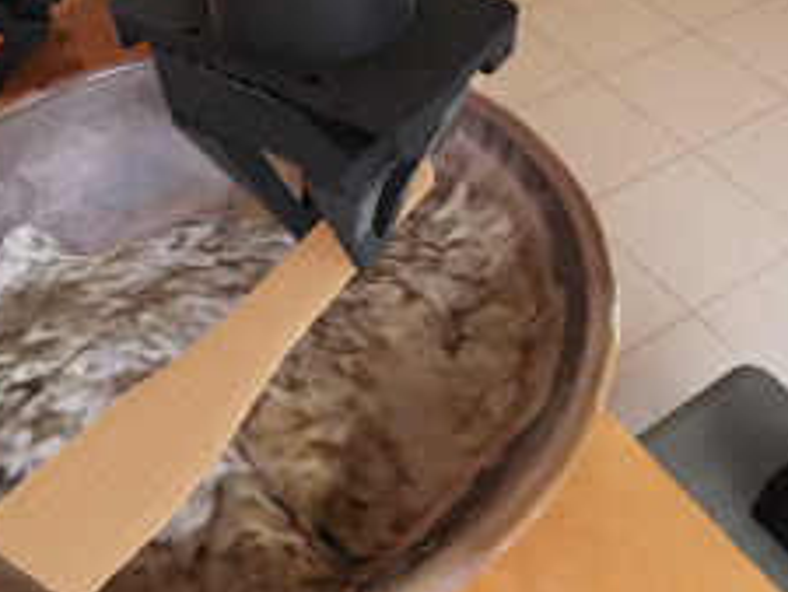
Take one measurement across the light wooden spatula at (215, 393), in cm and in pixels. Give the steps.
True size: about 13.8 cm
Endpoints: (21, 570), (353, 268)
Size in the image = sqrt((353 - 21)^2 + (570 - 268)^2) = 449 px
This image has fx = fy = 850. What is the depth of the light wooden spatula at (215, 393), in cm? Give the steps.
Distance from the camera = focal length * true size / size in the image = 850 * 13.8 / 449 = 26.1 cm
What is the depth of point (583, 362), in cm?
30.6
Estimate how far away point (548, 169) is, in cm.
37.3
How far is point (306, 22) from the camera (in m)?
0.213
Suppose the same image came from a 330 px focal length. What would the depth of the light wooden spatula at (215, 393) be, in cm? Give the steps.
Distance from the camera = focal length * true size / size in the image = 330 * 13.8 / 449 = 10.1 cm
